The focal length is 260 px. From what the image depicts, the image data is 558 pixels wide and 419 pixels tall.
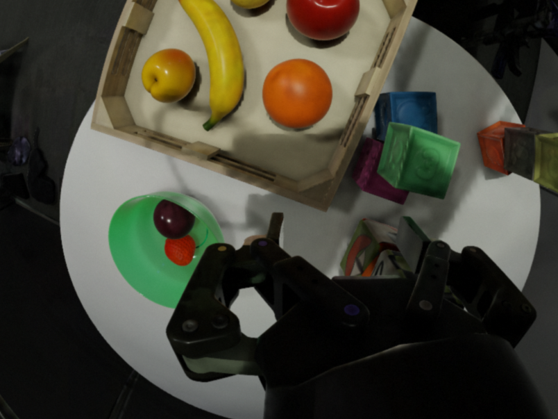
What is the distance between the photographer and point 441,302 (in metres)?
0.071

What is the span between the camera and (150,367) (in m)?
0.499

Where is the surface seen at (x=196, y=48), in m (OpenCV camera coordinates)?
(-0.100, -0.190, 0.250)

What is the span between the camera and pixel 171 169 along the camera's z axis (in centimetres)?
31.2

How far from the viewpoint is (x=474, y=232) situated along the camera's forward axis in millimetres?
323

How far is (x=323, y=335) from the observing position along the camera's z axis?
0.230 ft

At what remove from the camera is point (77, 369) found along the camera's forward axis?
0.578 metres

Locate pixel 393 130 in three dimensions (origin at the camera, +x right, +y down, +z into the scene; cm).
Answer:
(11.0, -7.6, 22.0)

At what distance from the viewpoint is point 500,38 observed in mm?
244

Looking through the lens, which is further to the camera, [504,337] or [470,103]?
[470,103]

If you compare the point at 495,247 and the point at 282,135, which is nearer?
the point at 282,135

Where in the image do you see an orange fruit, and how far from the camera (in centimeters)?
(296, 97), 20.7 centimeters

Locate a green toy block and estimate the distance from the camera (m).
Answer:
(404, 154), 0.186 m

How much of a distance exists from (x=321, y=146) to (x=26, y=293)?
1355 mm

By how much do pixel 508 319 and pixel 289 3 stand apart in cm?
28.0

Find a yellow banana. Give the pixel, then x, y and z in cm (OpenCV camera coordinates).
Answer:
[223, 80], at (-5.7, -12.8, 23.0)

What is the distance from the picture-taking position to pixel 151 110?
0.279m

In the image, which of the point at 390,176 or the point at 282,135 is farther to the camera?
the point at 282,135

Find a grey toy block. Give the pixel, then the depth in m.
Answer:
(521, 147), 0.191 m

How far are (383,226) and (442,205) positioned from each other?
104 millimetres

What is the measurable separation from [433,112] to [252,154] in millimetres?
208
